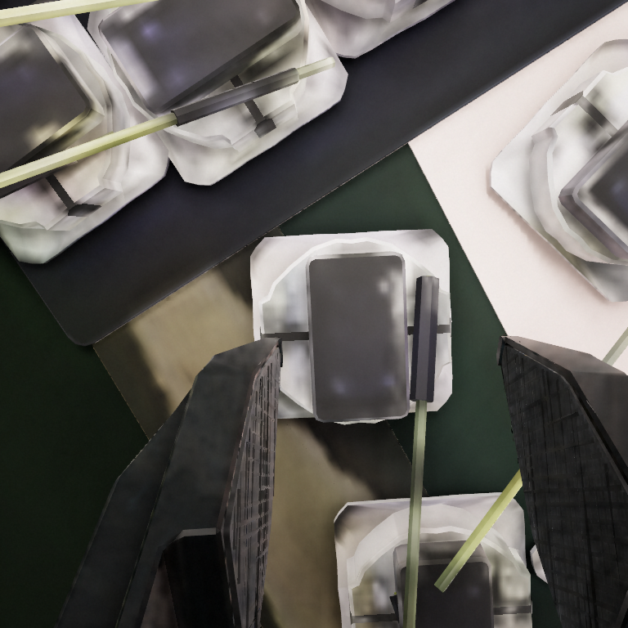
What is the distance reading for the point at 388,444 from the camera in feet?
0.56

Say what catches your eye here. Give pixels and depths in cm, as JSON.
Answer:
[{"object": "electrical module", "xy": [396, 301], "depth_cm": 13.9}]

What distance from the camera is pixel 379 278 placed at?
13.8cm

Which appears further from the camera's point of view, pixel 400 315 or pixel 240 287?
pixel 240 287

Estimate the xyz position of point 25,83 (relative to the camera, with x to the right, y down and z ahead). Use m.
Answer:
(-0.060, -0.048, 0.131)

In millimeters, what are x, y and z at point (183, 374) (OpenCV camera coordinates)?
(-35, 16, 169)

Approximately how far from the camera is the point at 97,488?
0.579 ft

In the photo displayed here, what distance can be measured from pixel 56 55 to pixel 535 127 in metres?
0.11

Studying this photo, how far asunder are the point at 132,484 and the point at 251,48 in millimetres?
95

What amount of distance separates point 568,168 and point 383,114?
0.151 feet

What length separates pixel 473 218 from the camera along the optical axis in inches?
6.37

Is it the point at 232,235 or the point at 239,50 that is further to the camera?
the point at 232,235

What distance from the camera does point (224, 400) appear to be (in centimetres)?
7.3

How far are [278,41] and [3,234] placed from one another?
8.4cm

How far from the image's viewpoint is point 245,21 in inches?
5.05

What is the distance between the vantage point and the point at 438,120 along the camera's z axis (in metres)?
0.16

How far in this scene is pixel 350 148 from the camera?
15.7cm

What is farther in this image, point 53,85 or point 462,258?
point 462,258
